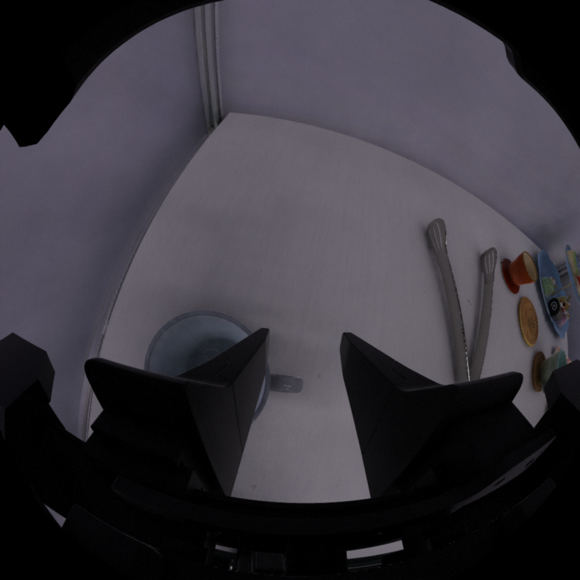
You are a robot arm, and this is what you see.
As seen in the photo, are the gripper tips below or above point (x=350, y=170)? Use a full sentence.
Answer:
In the photo, the gripper tips are below point (x=350, y=170).
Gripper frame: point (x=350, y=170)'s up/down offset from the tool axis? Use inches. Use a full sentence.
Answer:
In the end effector frame, the vertical misalignment between the approach axis and point (x=350, y=170) is 5.5 inches up.
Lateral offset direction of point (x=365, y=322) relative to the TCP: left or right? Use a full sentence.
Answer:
Compared with the jaws, point (x=365, y=322) is off to the right.
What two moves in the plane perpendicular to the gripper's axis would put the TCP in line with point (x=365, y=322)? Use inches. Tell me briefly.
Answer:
It's 3.0 inches right and 2.3 inches down.
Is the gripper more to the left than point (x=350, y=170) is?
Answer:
Yes
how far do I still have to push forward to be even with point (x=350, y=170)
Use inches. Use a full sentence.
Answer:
Looking down the gripper's axis, the fingertips are behind point (x=350, y=170) by 11.3 inches.
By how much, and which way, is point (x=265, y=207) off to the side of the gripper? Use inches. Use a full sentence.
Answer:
For the fingers to line up with point (x=265, y=207), the hand should shift 1.8 inches left.
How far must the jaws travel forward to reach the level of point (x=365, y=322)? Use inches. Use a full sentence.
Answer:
Point (x=365, y=322) lies ahead of the gripper tips, along the gripper axis, by 5.3 inches.
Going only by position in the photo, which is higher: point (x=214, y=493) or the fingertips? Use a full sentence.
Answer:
The fingertips are higher in the photo.
